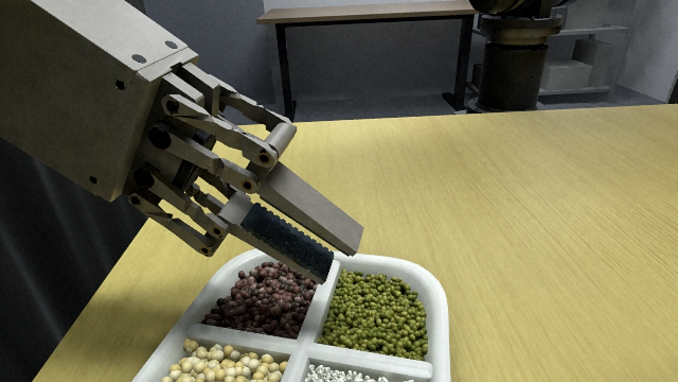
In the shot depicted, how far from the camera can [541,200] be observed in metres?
0.378

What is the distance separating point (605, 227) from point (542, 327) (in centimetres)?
14.6

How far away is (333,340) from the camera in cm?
22.3

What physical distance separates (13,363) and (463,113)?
98.5 centimetres

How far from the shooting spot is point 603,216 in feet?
1.144

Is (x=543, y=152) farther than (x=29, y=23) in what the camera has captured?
Yes

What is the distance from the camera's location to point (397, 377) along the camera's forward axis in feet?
0.649

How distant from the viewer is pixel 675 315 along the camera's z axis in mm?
249

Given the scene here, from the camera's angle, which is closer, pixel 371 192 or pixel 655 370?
pixel 655 370

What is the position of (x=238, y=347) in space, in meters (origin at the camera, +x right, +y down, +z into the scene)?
(-0.056, 0.088, 0.217)

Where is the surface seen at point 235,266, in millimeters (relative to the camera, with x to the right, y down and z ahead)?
(-73, 54, 274)

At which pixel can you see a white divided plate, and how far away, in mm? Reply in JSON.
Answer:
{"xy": [170, 347], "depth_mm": 216}

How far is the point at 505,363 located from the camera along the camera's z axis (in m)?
0.224

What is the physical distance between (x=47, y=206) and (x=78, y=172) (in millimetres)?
781

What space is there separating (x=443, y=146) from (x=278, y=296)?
328mm

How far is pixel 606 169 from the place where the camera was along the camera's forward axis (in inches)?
16.85

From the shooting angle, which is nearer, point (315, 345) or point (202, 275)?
point (315, 345)

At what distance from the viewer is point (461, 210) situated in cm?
36.7
